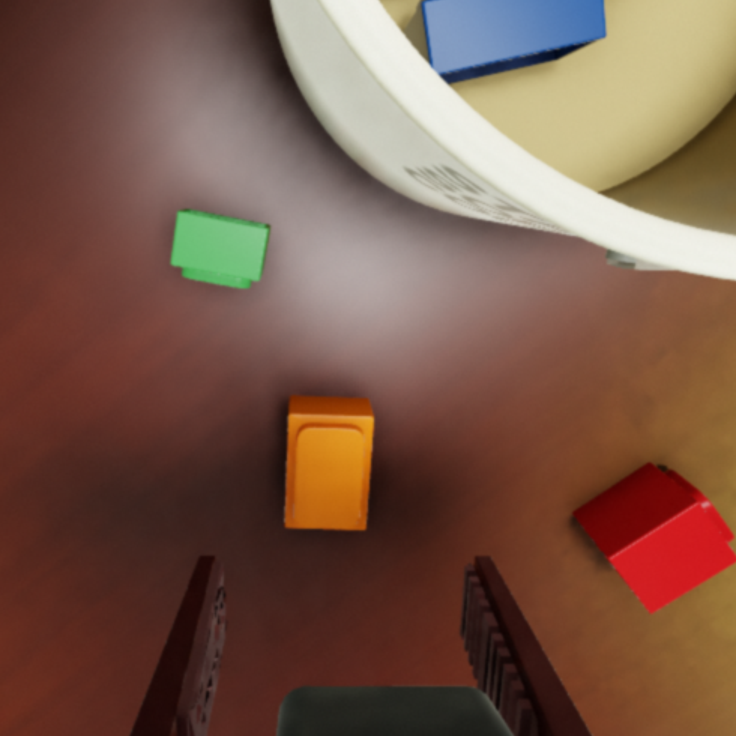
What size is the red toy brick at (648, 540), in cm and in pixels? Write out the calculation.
True size ~ 4.3 cm
Edge pixels: (611, 565), (708, 500)
Apparent size = sqrt((708 - 611)**2 + (565 - 500)**2) = 117 px
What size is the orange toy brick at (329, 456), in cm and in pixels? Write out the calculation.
True size ~ 4.9 cm
Edge pixels: (327, 528), (331, 396)
Apparent size = sqrt((331 - 327)**2 + (528 - 396)**2) = 132 px
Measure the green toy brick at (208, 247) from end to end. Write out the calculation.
True size ~ 3.2 cm
Edge pixels: (172, 240), (265, 258)
Apparent size = sqrt((265 - 172)**2 + (258 - 240)**2) = 95 px
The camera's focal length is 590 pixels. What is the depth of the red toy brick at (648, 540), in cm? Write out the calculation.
Distance from the camera = focal length * true size / apparent size = 590 * 4.3 / 117 = 21.7 cm
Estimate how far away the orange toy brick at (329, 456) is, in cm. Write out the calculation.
Distance from the camera = focal length * true size / apparent size = 590 * 4.9 / 132 = 21.9 cm
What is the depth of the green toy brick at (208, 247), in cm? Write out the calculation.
Distance from the camera = focal length * true size / apparent size = 590 * 3.2 / 95 = 19.9 cm
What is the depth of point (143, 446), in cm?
23.9
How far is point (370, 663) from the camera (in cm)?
26.7
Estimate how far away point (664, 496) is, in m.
0.22
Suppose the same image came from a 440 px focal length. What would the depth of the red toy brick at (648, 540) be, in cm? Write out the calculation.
Distance from the camera = focal length * true size / apparent size = 440 * 4.3 / 117 = 16.2 cm
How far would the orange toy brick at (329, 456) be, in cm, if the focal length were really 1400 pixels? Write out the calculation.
Distance from the camera = focal length * true size / apparent size = 1400 * 4.9 / 132 = 52.0 cm
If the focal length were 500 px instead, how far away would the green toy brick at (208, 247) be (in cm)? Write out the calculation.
Distance from the camera = focal length * true size / apparent size = 500 * 3.2 / 95 = 16.8 cm
